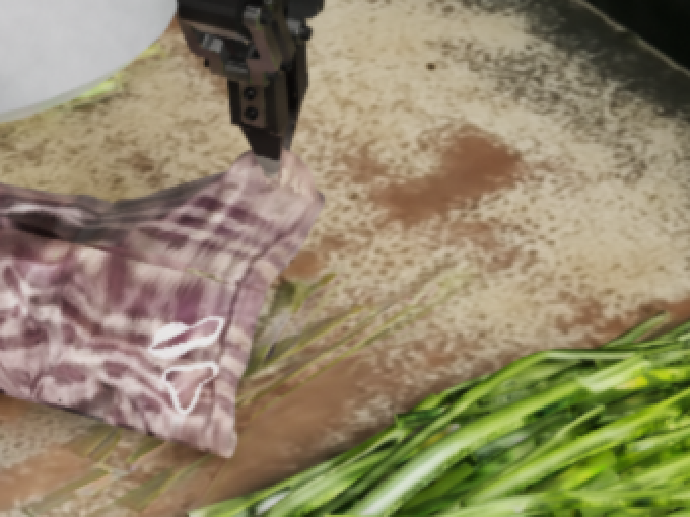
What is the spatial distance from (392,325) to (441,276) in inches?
1.50

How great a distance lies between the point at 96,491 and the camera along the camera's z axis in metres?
1.306

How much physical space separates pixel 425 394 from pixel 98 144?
0.224 m

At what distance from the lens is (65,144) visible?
1.486 m

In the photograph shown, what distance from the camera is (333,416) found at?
1.340m

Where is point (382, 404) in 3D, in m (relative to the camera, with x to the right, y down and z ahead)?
(0.015, 0.059, 1.345)

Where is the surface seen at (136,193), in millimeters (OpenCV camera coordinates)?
(-91, -28, 1457)

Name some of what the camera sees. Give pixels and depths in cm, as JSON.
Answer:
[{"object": "green stalk", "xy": [486, 426], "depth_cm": 124.4}, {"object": "purple plaid cloth", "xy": [100, 333], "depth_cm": 131.2}]

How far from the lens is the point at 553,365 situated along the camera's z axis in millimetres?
1330

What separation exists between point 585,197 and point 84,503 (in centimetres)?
28.2

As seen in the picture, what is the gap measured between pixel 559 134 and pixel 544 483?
0.950 ft

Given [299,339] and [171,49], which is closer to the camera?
[299,339]

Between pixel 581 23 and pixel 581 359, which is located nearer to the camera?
pixel 581 359

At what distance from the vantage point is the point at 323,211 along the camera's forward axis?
1.445m

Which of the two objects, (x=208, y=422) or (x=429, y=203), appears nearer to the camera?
(x=208, y=422)

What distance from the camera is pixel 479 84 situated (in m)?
1.518

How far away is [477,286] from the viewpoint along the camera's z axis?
4.604 feet

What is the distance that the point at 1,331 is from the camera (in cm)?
132.8
